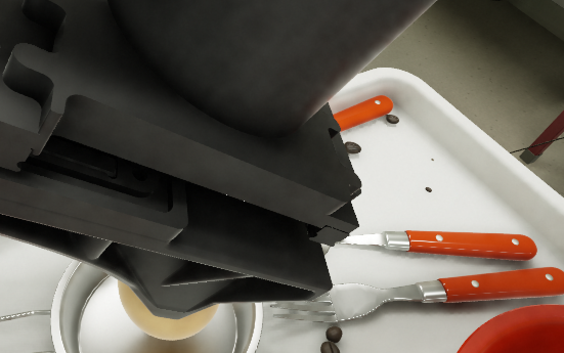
I want to know how far the spoon located at (490, 240) is from the camera. 31.1 cm
Going by depth from the camera, is the point at (261, 323) the nearer one relative to the fork located at (347, 306)? (Y/N) Y
What's the camera's distance to the point at (30, 265)? 24.0 cm
Given the point at (66, 236) and the point at (127, 280), return the one closer to the camera. The point at (66, 236)
Range to the point at (169, 101)? 8.5 cm
What's the camera's distance to the point at (457, 123)? 36.4 cm
